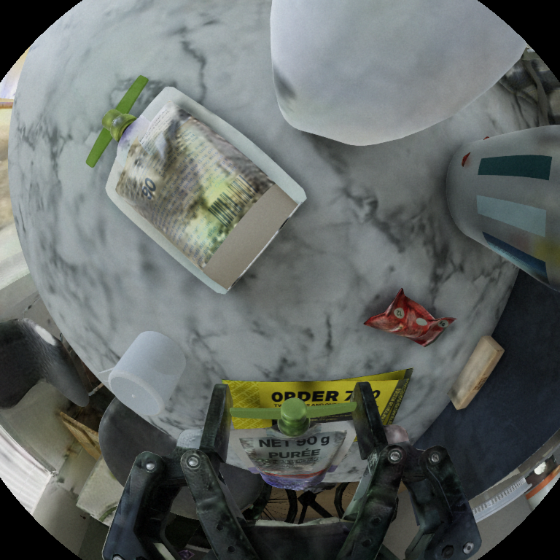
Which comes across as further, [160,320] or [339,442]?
[160,320]

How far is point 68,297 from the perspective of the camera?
15.2 centimetres

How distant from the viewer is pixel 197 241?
0.333 feet

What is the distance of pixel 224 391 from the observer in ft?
0.338

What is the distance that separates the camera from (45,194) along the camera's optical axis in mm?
116

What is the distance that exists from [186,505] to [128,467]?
0.502 ft

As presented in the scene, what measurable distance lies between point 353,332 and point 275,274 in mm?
68

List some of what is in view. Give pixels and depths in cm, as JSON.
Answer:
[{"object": "food pouch", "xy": [168, 185], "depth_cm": 9.4}, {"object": "small white translucent cup", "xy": [143, 390], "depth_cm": 11.9}, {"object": "chair", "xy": [38, 364], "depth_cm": 64.8}]

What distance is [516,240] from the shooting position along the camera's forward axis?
0.064 m

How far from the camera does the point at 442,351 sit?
162 mm

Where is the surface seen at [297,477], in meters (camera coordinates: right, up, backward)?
(0.014, -0.156, -0.140)

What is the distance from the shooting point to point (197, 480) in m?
0.062

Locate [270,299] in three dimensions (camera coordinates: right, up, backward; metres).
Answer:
(-0.006, -0.012, -0.145)

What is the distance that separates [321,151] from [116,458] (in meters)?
0.600

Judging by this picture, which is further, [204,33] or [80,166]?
[80,166]

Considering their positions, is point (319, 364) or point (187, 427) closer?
point (319, 364)

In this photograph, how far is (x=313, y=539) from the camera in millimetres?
45

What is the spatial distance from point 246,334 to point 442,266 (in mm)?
142
